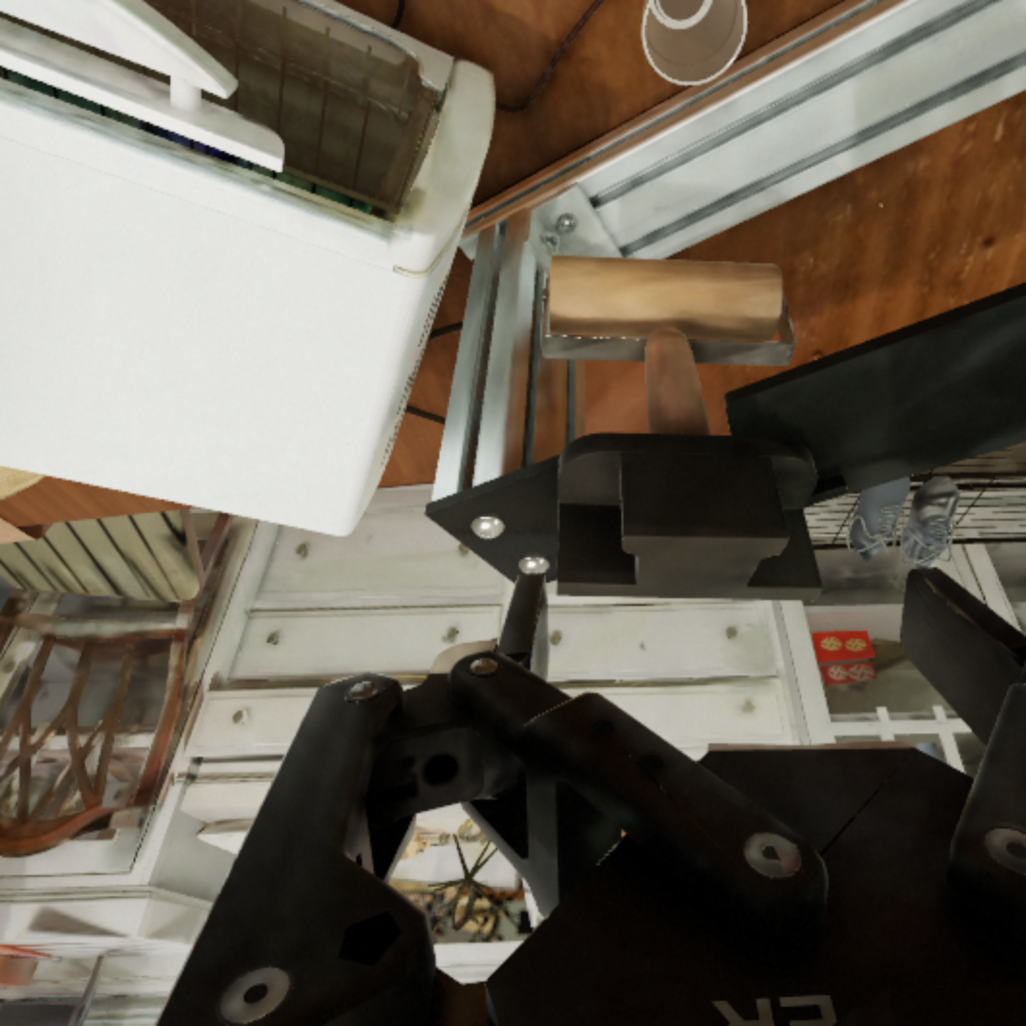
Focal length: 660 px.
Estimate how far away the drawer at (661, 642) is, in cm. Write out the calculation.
True size: about 18.7 cm
Edges: (661, 606), (663, 679)
Size in the image = sqrt((663 - 661)^2 + (679 - 606)^2) = 73 px
Distance from the camera = focal length * true size / size in the image = 660 * 18.7 / 73 = 169.1 cm
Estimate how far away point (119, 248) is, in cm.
25.5
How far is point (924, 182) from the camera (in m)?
0.457
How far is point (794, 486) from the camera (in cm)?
26.4
